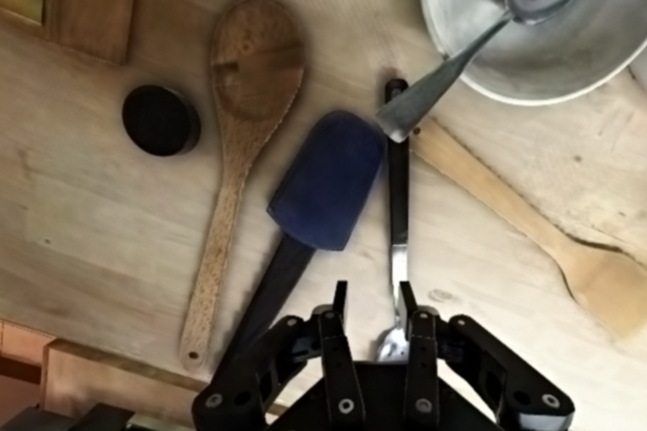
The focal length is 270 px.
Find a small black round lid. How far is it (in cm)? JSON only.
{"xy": [177, 123], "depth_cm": 20.1}
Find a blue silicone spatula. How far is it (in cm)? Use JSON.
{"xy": [312, 188], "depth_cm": 22.0}
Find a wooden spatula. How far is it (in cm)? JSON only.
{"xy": [590, 281], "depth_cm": 24.5}
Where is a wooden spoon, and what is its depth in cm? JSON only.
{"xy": [273, 77], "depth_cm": 20.0}
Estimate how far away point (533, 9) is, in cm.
17.6
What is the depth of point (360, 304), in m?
0.26
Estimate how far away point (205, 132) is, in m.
0.22
